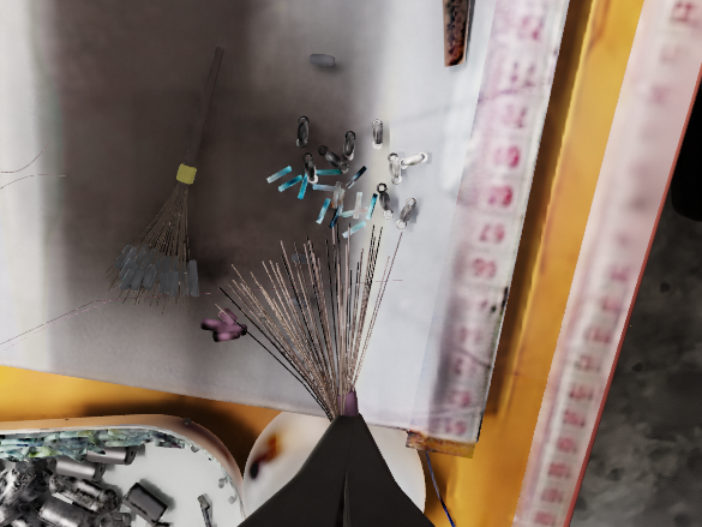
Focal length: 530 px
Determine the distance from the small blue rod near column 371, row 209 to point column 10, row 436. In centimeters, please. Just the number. 16.0
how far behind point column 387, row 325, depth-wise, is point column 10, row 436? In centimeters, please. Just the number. 4.2
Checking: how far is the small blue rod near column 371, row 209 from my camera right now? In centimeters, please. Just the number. 13.9
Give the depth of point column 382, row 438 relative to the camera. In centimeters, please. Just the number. 16.3
